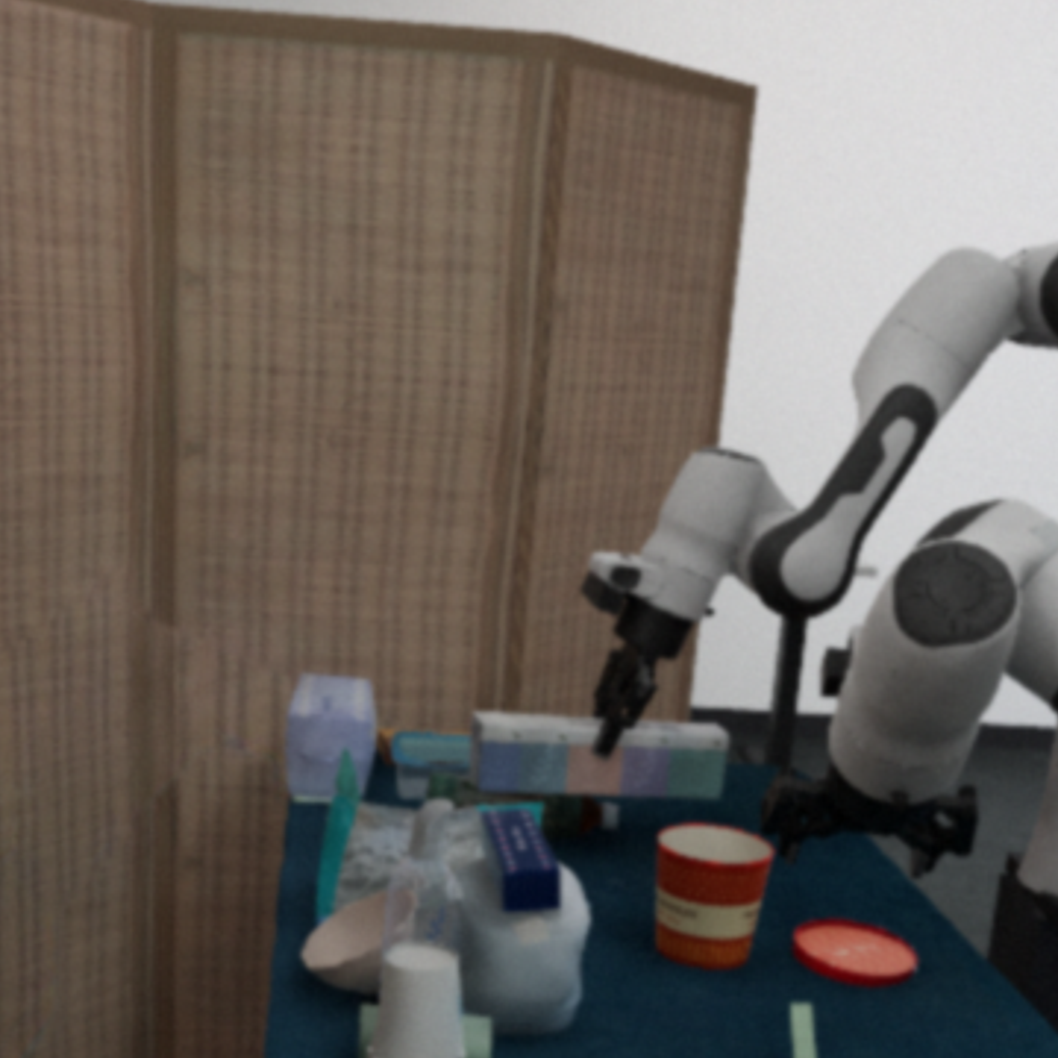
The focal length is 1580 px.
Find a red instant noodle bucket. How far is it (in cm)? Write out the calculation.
Pixel: (718, 918)
Edge pixels: (685, 963), (720, 826)
Size in the image = sqrt((720 - 685)**2 + (963 - 826)**2) = 141 px
True size ~ 14.5 cm
Depth = focal length * true size / size in the image = 1580 * 14.5 / 141 = 162.5 cm
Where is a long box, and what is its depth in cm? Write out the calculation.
Pixel: (565, 759)
Edge pixels: (470, 751), (725, 760)
Size in the image = sqrt((725 - 470)**2 + (760 - 751)**2) = 255 px
True size ~ 27.4 cm
Depth = focal length * true size / size in the image = 1580 * 27.4 / 255 = 169.8 cm
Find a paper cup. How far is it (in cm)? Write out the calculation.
Pixel: (409, 1033)
Edge pixels: (379, 1008), (461, 1008)
Size in the image = 461 - 379 = 82 px
True size ~ 6.1 cm
Depth = focal length * true size / size in the image = 1580 * 6.1 / 82 = 117.5 cm
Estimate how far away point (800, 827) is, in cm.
113.9
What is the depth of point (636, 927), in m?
1.591
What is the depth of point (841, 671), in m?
1.092
